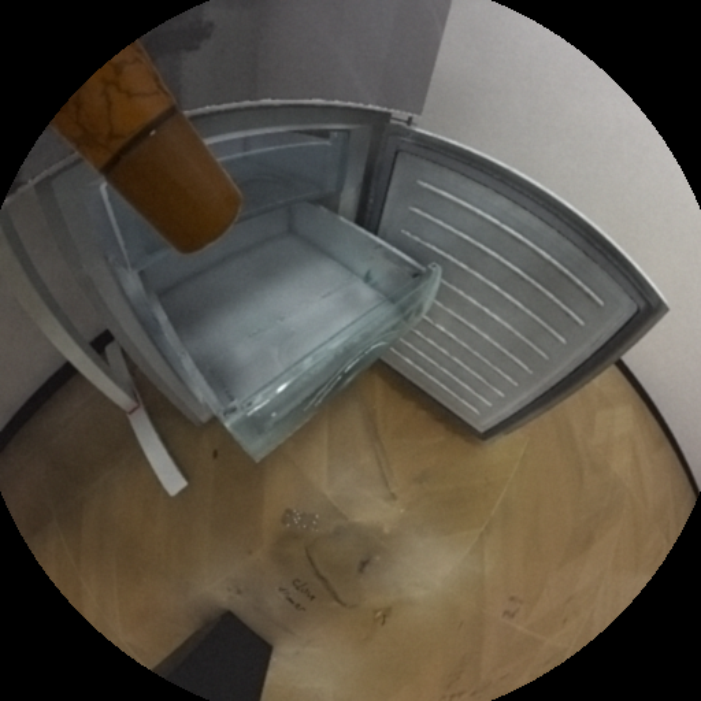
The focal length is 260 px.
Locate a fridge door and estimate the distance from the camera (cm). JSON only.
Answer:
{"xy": [534, 277], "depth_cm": 31.9}

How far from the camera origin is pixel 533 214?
0.874ft

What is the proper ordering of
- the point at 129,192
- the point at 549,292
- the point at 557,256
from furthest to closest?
the point at 549,292, the point at 557,256, the point at 129,192

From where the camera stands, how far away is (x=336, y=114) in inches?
10.97

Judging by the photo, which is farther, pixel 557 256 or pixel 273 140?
pixel 273 140

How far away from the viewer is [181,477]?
0.486 m

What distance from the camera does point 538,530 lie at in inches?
20.73

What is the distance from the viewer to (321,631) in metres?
0.343

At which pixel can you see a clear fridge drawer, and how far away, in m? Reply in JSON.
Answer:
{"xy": [300, 269], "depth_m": 0.505}

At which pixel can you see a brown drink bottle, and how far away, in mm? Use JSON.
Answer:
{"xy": [141, 166], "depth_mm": 76}

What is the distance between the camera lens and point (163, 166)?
0.275ft

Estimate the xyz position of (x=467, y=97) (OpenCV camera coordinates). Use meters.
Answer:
(0.672, -1.451, 0.875)

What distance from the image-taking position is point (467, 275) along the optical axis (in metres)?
0.401

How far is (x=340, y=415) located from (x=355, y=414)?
42 millimetres

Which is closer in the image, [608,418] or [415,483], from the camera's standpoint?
[415,483]

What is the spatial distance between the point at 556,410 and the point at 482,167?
0.973 m

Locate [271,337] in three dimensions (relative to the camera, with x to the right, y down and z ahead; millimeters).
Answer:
(-124, -21, 398)

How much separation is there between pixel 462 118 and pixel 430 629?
2.205 meters

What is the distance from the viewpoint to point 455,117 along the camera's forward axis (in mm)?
1011

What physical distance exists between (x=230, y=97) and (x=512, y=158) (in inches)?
61.72
